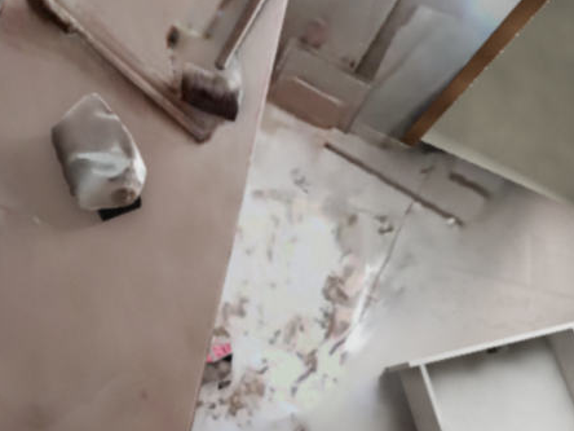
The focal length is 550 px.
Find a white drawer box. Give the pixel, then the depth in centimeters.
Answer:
[535, 408], 196.9 centimeters

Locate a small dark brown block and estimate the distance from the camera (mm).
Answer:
[207, 96], 779 mm

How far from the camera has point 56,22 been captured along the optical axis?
775 millimetres

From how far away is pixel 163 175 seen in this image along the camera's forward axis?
2.417ft

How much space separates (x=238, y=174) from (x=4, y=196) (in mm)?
312

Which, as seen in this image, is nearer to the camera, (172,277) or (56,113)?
(172,277)

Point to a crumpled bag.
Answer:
(91, 137)

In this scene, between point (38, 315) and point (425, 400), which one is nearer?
point (38, 315)

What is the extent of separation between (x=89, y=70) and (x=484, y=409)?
1.70 m

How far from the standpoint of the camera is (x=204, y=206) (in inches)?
28.93

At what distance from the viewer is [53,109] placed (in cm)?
73.2

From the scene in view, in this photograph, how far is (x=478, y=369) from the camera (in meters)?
1.96

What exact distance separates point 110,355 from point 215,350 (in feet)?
3.81

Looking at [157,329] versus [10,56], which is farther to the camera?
[10,56]

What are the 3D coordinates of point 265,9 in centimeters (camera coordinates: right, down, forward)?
(-3.8, -33.6, 91.5)

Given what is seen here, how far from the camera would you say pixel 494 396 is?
1.94 meters

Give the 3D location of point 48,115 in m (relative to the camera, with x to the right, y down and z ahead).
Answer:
(-0.329, -0.138, 0.725)

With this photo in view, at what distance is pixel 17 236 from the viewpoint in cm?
64.5

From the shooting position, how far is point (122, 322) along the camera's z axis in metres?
0.64

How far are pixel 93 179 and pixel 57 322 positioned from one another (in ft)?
0.59
